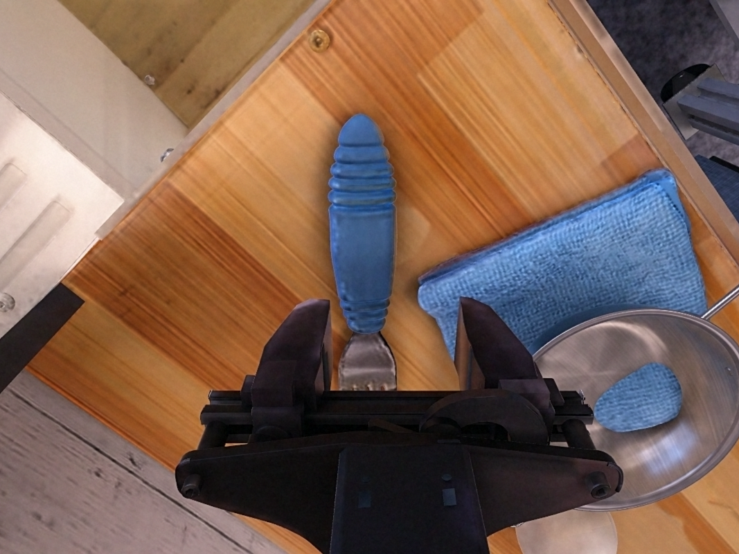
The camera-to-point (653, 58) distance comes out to 0.695 m.
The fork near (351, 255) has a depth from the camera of 0.212 m.
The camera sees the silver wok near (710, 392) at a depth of 0.234 m.
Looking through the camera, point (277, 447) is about 0.128 m away.
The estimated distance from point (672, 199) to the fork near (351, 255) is 0.121 m.
